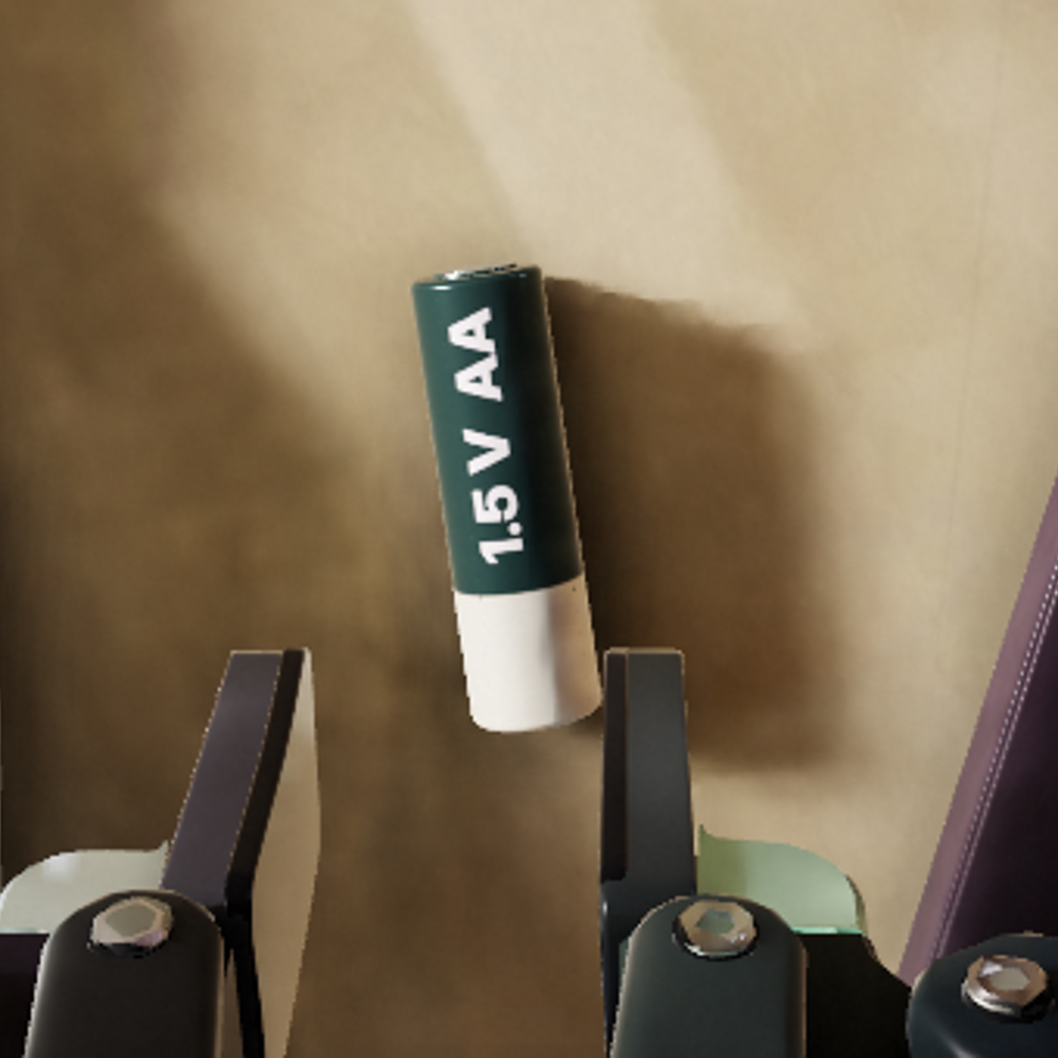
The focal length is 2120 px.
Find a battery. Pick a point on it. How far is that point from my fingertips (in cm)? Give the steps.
Where the fingertips would meet: at (461, 751), depth ≈ 18.8 cm
Battery: at (533, 679), depth ≈ 22.3 cm
Forward = object depth − fingertip depth = 22.3 − 18.8 = 3.5 cm
Right of the fingertips ≈ 0.6 cm
Down from the fingertips ≈ 0.0 cm
Straight-line distance = √(forward² + right² + down²) = √(3.5² + 0.6² + 0.0²) = 3.6 cm
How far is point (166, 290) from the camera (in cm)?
22.9
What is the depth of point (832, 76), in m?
0.236
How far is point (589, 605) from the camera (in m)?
0.238
